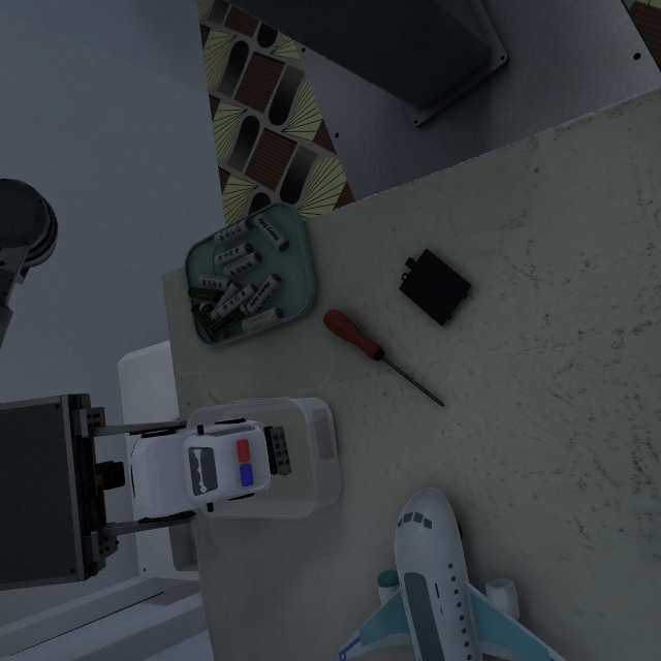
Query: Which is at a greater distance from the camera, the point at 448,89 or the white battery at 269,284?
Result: point at 448,89
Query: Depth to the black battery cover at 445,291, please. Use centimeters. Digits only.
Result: 54.2
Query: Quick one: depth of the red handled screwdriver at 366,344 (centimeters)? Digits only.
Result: 58.1
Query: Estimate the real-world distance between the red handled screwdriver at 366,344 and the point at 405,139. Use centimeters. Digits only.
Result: 63.8
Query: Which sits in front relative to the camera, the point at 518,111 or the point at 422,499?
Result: point at 422,499
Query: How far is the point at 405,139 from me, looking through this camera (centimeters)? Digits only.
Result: 110.8
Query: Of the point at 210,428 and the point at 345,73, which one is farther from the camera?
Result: point at 345,73
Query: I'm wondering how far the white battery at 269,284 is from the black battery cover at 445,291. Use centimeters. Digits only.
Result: 19.6
